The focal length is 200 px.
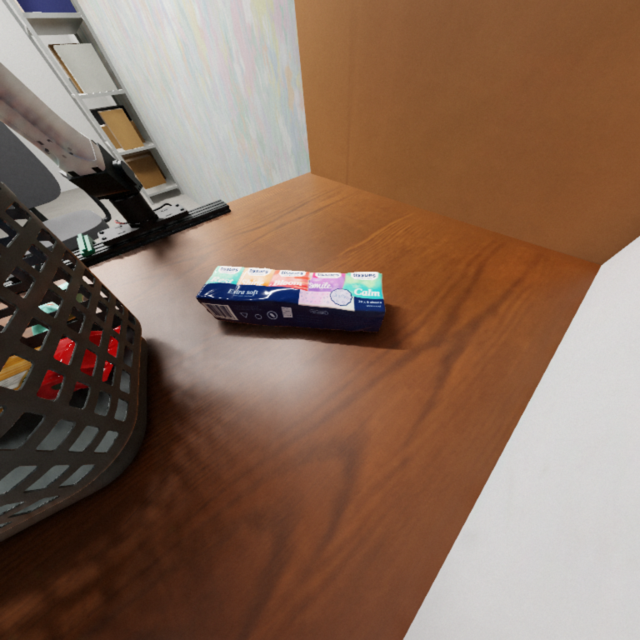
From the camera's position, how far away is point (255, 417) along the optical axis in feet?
0.771

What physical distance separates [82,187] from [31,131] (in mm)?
102

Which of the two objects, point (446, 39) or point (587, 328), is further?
point (446, 39)

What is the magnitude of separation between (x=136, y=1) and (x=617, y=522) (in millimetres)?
2254

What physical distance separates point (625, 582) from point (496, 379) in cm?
19.3

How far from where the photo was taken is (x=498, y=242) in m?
0.405

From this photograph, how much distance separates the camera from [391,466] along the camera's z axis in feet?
0.652

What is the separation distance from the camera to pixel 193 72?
1003mm

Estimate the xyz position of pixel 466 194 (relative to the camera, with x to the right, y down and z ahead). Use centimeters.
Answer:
(31.9, -27.4, 42.9)

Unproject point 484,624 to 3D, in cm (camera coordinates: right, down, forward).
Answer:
(8.9, 16.4, 10.6)

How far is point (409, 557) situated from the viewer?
0.162 metres

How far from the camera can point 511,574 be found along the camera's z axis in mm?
113

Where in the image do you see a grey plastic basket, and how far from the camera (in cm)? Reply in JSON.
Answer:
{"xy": [56, 462], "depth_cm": 14.5}

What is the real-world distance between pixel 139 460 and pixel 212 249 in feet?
1.344

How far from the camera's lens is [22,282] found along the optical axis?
234 mm

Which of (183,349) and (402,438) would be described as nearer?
(402,438)

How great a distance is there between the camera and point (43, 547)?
0.594ft

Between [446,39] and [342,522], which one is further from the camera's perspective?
[446,39]
